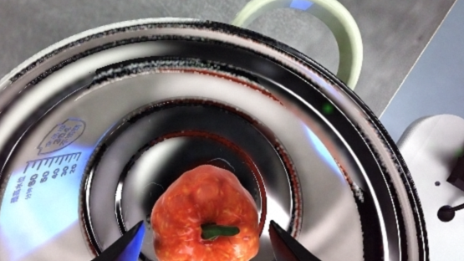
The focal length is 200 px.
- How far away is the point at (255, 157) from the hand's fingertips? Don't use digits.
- Seventy millimetres.
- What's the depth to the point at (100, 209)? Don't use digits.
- One hundred eighty-two millimetres.
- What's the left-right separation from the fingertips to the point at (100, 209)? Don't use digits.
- Ninety-six millimetres to the left.
